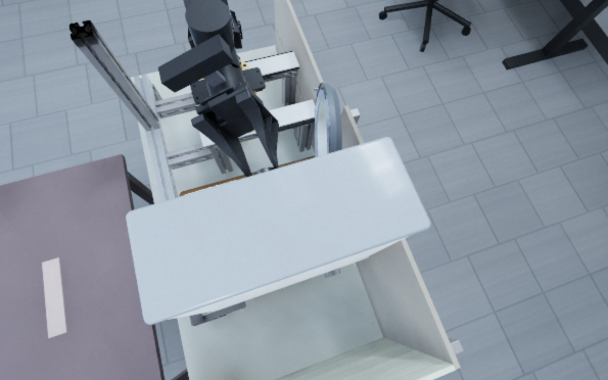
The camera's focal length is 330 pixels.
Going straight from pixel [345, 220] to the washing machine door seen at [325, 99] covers 334 mm.
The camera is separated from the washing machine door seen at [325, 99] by 675 mm.
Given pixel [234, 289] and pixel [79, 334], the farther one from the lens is pixel [79, 334].
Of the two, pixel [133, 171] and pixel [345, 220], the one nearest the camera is pixel [345, 220].
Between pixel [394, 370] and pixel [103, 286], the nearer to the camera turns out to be pixel [394, 370].
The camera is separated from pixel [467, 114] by 2087 mm.
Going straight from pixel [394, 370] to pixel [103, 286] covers 825 mm.
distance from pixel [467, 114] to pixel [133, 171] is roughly 2057 mm
